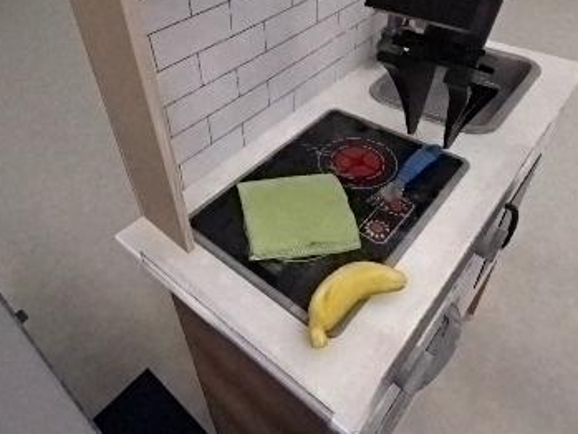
1. Can you tell me which is farther away, the yellow banana at (341, 282) or the green cloth at (290, 219)?
[A] the green cloth
[B] the yellow banana
[A]
2. Which has the larger distance to the camera, pixel (144, 371) or the utensil at (419, 163)?
[A] the utensil at (419, 163)
[B] pixel (144, 371)
[B]
3. If I'm looking through this camera, how far away is pixel (530, 65)?
[A] 14 inches
[B] 26 inches
[C] 7 inches
[B]
